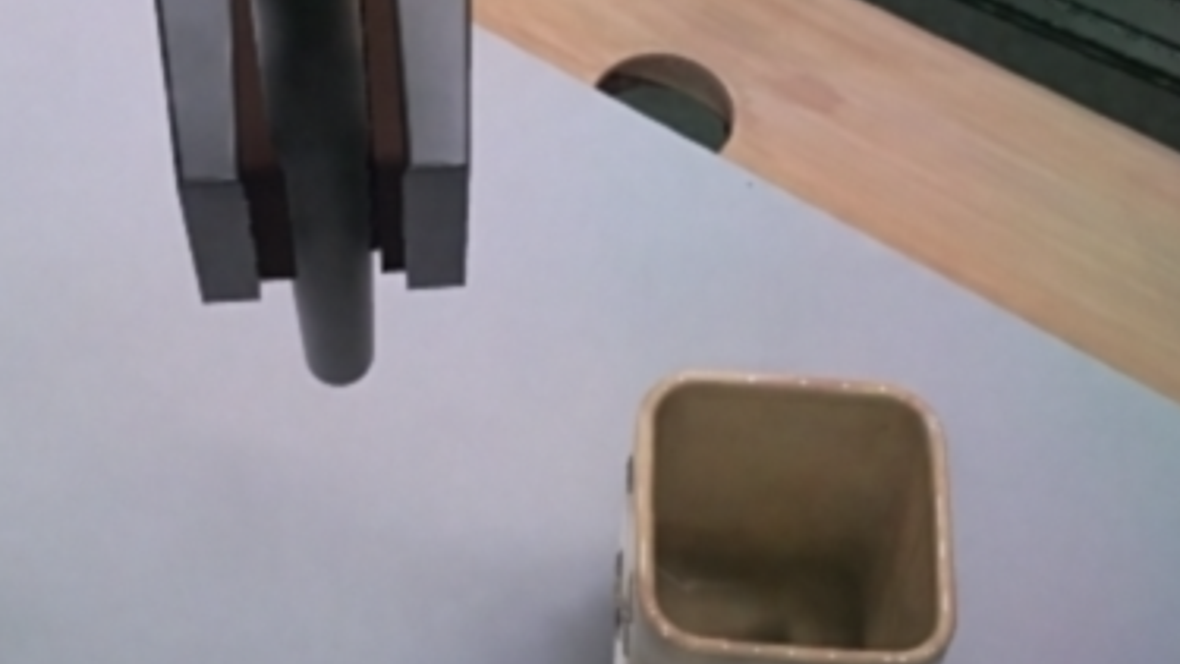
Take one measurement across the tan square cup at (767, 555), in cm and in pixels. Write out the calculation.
Real span ≈ 9.2 cm
Edge pixels: (616, 555), (953, 555)
Span in pixels = 953 − 616 = 337 px
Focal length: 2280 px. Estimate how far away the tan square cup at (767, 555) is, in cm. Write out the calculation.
Depth = focal length × real span / span in pixels = 2280 × 9.2 / 337 = 62.2 cm
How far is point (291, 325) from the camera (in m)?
0.756
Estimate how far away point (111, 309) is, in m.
0.762
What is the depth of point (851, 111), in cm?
82.2
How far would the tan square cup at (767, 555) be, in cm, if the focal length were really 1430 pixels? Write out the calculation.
Depth = focal length × real span / span in pixels = 1430 × 9.2 / 337 = 39.0 cm
